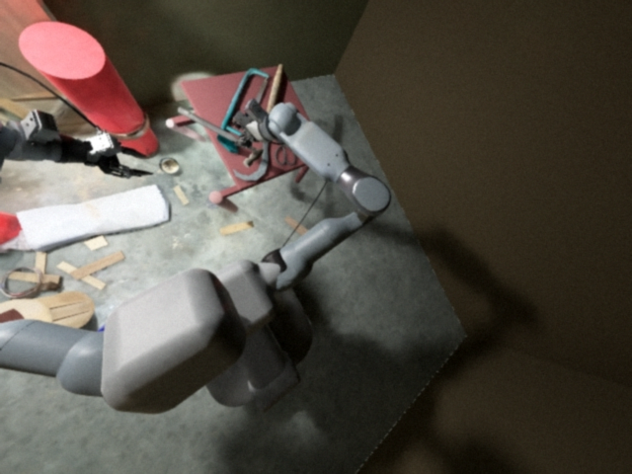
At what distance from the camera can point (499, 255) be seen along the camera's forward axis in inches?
52.21

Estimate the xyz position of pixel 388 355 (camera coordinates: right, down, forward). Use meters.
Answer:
(0.581, 0.944, 1.565)

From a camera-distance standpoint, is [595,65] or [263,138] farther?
[595,65]

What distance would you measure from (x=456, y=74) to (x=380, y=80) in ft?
1.718

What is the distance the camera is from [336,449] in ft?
4.361

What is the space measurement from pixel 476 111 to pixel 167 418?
236.0 cm

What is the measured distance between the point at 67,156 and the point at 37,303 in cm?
74.8

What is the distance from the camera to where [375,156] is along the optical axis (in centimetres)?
177.8

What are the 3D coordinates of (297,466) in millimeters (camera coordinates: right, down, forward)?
(-115, 1447, 1234)

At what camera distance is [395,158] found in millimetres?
1623

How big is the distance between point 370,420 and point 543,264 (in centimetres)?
154.2

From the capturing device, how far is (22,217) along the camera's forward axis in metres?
0.885

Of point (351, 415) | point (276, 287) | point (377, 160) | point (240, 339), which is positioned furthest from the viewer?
point (377, 160)

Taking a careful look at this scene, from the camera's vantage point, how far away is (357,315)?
151.5 cm

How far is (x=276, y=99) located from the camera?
1.006 m

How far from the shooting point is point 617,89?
2.395 feet

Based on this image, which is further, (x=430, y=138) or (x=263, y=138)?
(x=430, y=138)
